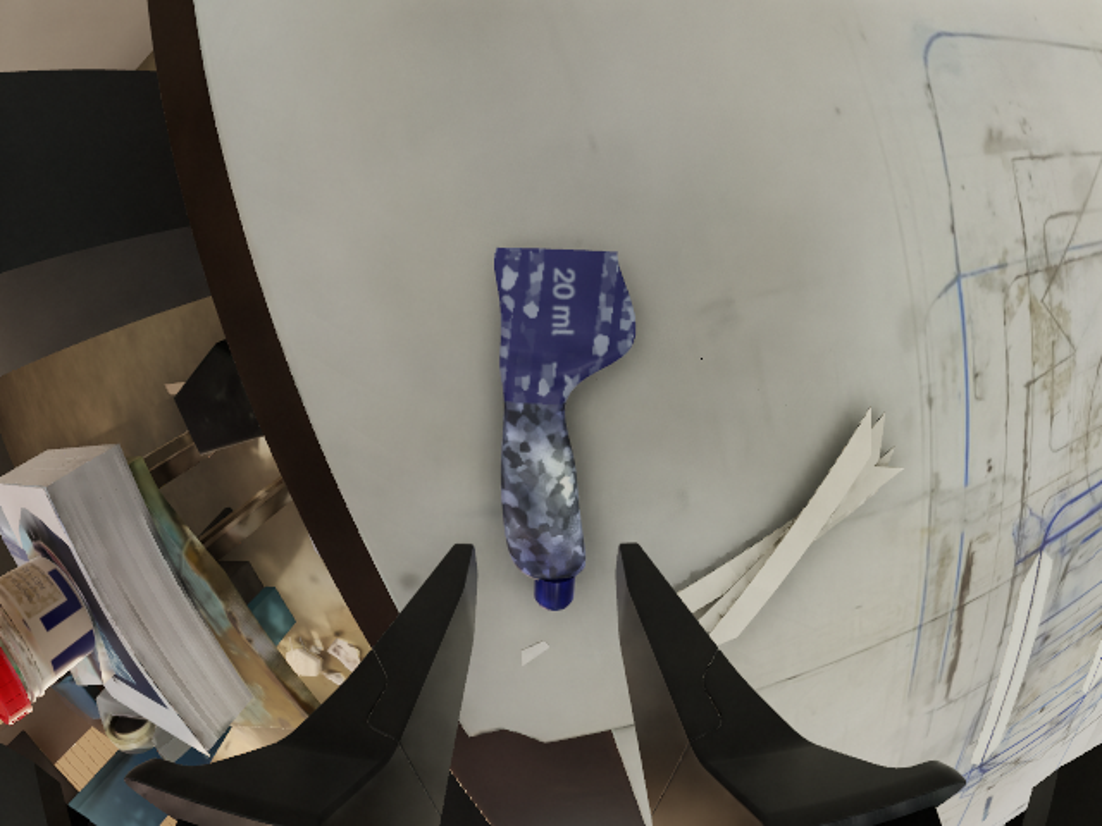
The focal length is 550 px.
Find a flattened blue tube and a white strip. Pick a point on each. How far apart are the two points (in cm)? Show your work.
Flattened blue tube: pixel (582, 295), depth ≈ 12.4 cm
White strip: pixel (763, 592), depth ≈ 14.5 cm
Offset across the image ≈ 9.6 cm
Depth offset = 14.5 − 12.4 = 2.1 cm
Total distance = √(offset across the image² + depth offset²) = √(9.6² + 2.1²) = 9.8 cm
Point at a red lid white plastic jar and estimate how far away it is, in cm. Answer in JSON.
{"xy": [45, 610], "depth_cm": 30.5}
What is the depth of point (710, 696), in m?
0.07
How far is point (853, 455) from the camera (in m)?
0.13
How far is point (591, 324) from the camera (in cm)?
12.5
